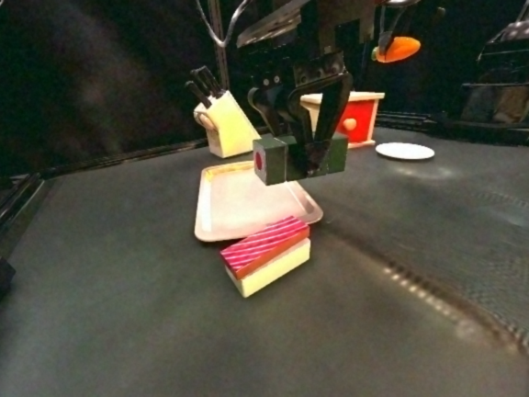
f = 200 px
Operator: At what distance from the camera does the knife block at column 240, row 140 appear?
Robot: Approximately 18.0 in
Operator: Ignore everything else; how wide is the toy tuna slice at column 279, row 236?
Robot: Approximately 1.0 in
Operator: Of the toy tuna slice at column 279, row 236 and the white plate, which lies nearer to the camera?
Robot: The toy tuna slice
